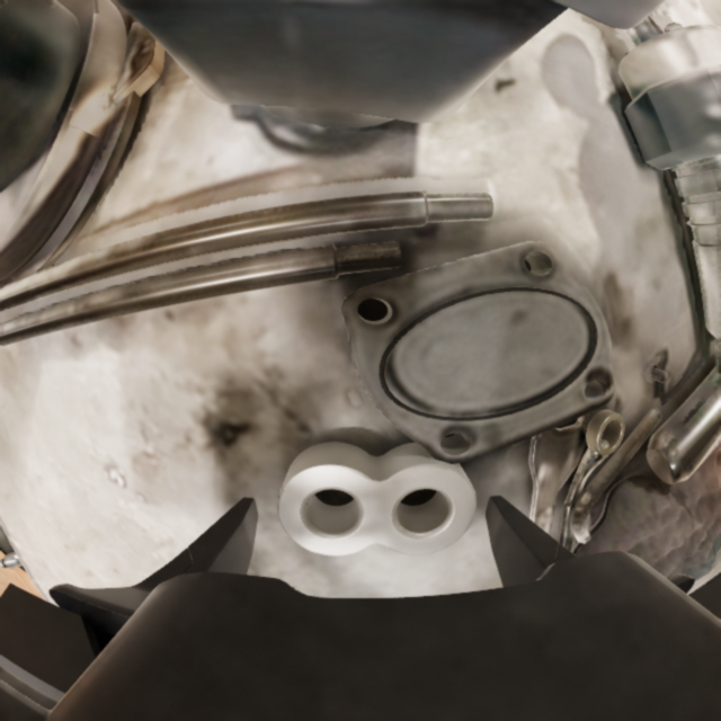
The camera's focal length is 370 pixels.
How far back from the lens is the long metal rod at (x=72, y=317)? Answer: Around 4.9in
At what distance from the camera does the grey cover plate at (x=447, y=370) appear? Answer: Around 4.8in
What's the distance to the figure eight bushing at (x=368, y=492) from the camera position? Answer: Around 4.9in
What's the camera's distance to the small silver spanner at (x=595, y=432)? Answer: Around 5.1in
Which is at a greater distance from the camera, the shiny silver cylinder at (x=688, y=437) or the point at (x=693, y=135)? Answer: The shiny silver cylinder at (x=688, y=437)
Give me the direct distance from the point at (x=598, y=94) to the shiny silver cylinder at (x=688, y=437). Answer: Around 6.6in
